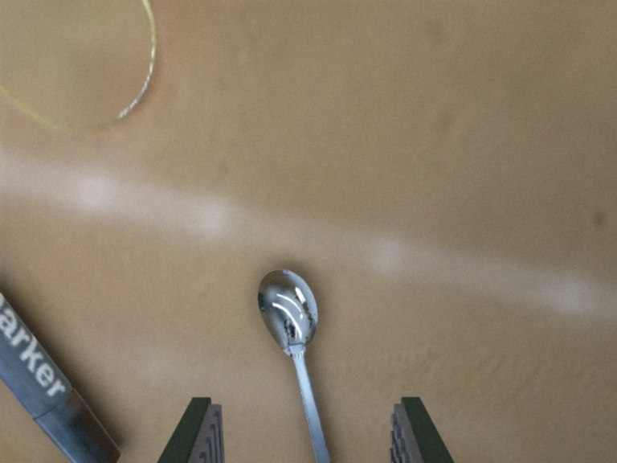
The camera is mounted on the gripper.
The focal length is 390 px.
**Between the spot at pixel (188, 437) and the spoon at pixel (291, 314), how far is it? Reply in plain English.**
It comes to 4.0 in.

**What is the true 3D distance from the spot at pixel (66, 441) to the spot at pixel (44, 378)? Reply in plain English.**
Somewhere around 1.3 in.

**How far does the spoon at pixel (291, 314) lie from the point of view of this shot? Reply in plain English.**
It's about 7.3 in away.

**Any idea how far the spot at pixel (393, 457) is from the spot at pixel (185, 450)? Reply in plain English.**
Roughly 2.0 in.

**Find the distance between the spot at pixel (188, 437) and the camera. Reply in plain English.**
The depth is 3.4 in.

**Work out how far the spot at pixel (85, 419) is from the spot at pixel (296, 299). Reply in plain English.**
roughly 4.7 in

